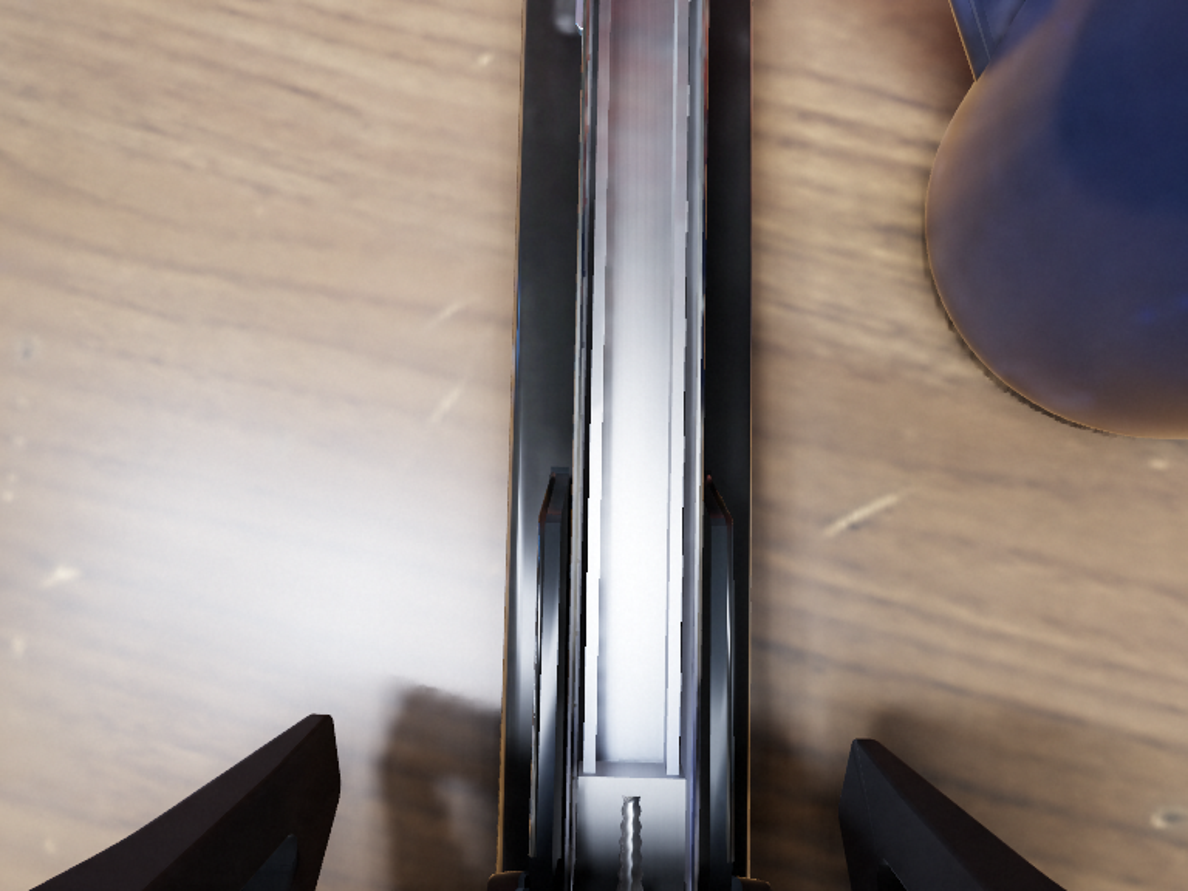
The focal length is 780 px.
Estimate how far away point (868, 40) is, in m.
0.133
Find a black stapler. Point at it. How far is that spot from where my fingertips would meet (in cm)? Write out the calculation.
Where the fingertips would meet: at (590, 761), depth ≈ 10.7 cm
Black stapler: at (607, 418), depth ≈ 9.8 cm
Ahead = object depth - fingertip depth = 9.8 - 10.7 = -0.9 cm
Right of the fingertips ≈ 0.2 cm
Down from the fingertips ≈ -4.7 cm
Straight-line distance = √(ahead² + right² + down²) = √((-0.9)² + 0.2² + (-4.7)²) = 4.8 cm
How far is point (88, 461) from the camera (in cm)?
12.6
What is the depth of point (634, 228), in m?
0.099
